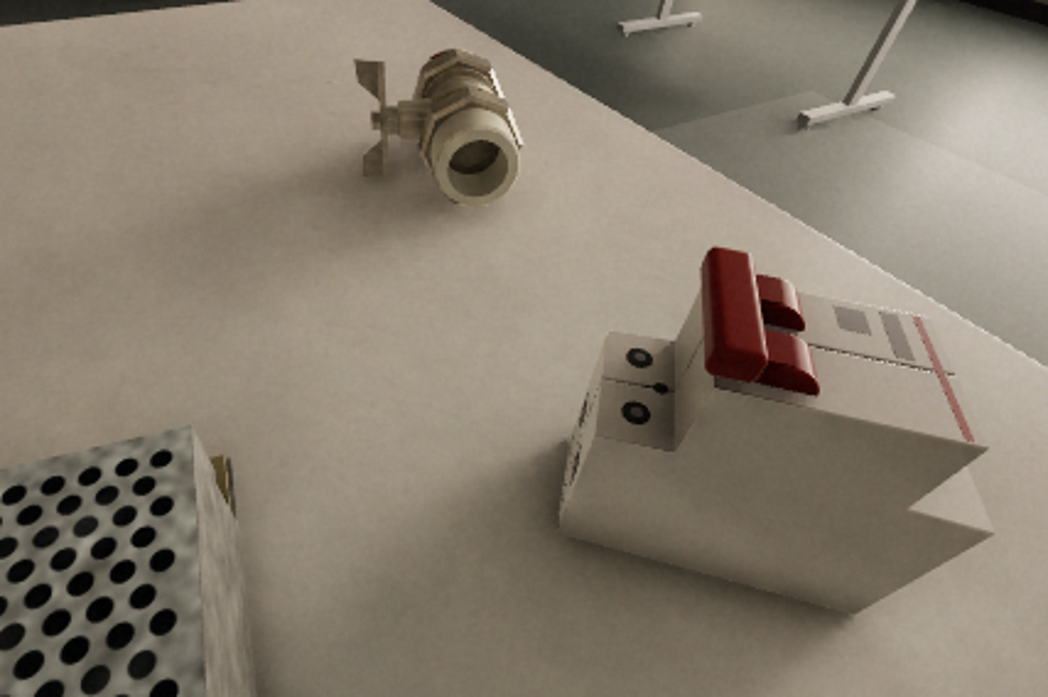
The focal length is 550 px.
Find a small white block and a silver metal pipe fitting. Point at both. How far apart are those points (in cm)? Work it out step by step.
Small white block: pixel (749, 428), depth ≈ 10.2 cm
Silver metal pipe fitting: pixel (479, 133), depth ≈ 21.9 cm
Gap across the image ≈ 11.1 cm
Depth gap = 21.9 − 10.2 = 11.7 cm
Total distance = √(gap across the image² + depth gap²) = √(11.1² + 11.7²) = 16.1 cm
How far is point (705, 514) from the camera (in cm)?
12.5
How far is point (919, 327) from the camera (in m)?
0.110
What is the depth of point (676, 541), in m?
0.136
